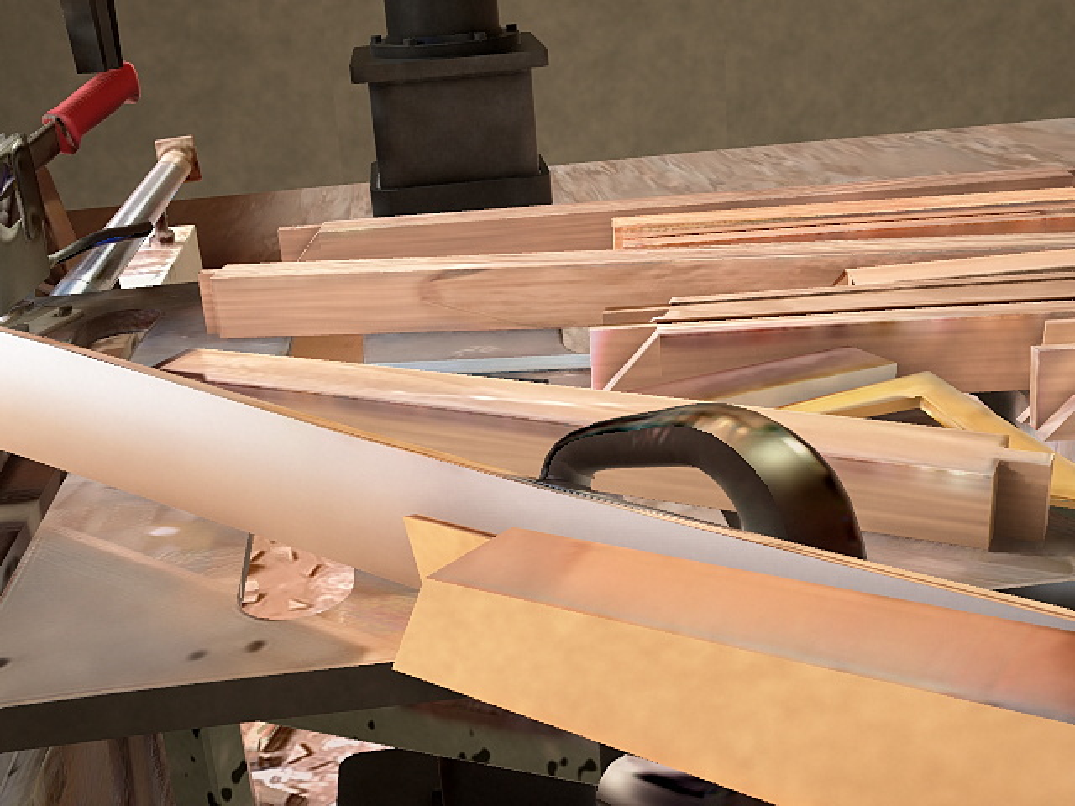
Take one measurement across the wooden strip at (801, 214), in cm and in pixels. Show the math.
Physical size ≈ 26.8 cm
Opposite edges: (613, 234), (1067, 188)
Apparent size = √((1067 - 613)² + (234 - 188)²) = 456 px
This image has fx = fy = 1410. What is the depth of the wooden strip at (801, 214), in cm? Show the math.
Depth = focal length × physical size / apparent size = 1410 × 26.8 / 456 = 82.9 cm
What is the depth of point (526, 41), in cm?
127.3
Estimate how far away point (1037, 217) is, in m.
0.774
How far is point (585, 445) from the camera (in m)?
0.447
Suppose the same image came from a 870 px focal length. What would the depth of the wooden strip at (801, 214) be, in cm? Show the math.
Depth = focal length × physical size / apparent size = 870 × 26.8 / 456 = 51.1 cm
